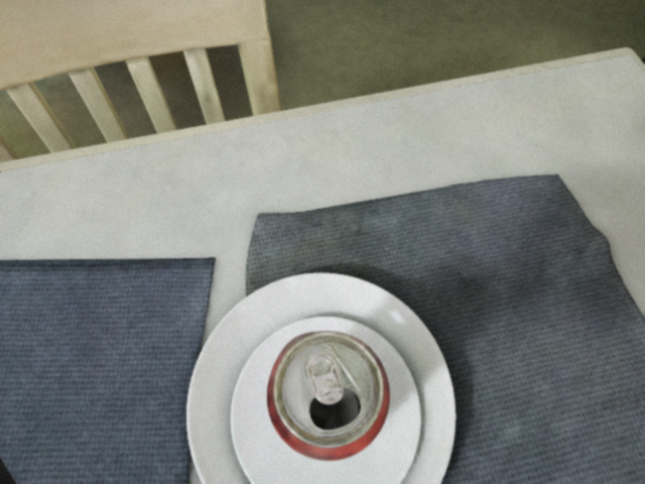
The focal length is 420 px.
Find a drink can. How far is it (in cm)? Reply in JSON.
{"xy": [349, 384], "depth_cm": 21.4}
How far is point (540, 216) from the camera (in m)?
0.41
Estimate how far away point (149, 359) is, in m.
0.34
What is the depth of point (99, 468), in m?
0.31
